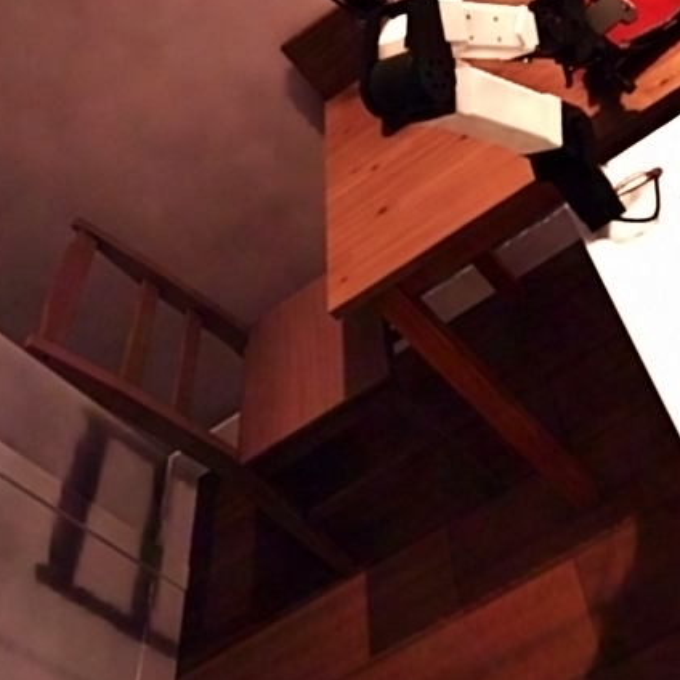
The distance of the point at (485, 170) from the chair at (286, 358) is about 0.78 m.
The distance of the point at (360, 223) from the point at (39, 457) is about 1.19 m.
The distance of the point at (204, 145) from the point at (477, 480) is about 0.97 m.
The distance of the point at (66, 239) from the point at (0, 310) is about 0.28 m.
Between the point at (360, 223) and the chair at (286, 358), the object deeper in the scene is the chair at (286, 358).
